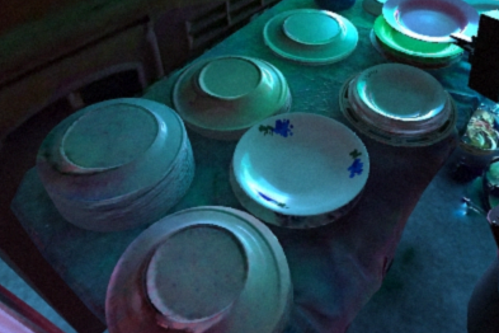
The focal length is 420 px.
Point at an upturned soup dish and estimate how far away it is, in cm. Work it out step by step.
Pixel: (232, 99)
Edge pixels: (170, 92), (288, 92)
Size in pixels = 288 - 170 = 118 px
Actual size: about 24.3 cm
Depth = focal length * actual size / size in pixels = 420 * 24.3 / 118 = 86.5 cm
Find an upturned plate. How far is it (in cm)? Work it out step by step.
Pixel: (311, 27)
Edge pixels: (264, 34), (357, 34)
Size in pixels = 357 - 264 = 93 px
Actual size: about 24.3 cm
Depth = focal length * actual size / size in pixels = 420 * 24.3 / 93 = 109.7 cm
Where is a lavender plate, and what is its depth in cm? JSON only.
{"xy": [434, 9], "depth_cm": 104.7}
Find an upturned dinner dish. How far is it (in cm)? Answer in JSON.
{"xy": [103, 156], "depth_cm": 66.6}
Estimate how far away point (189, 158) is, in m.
0.742
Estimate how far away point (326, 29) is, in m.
1.063
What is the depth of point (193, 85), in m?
0.833
